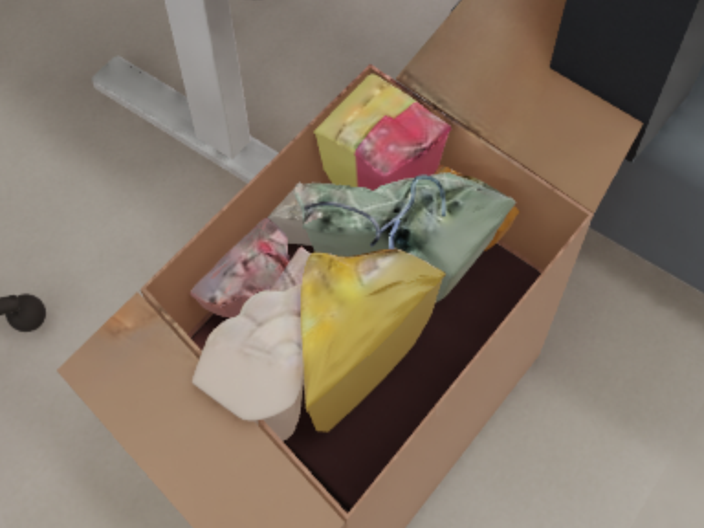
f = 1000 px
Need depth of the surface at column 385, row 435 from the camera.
47 in
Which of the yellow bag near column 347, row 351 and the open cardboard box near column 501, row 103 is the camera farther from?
the open cardboard box
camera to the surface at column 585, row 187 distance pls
47 in
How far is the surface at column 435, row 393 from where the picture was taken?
48 in
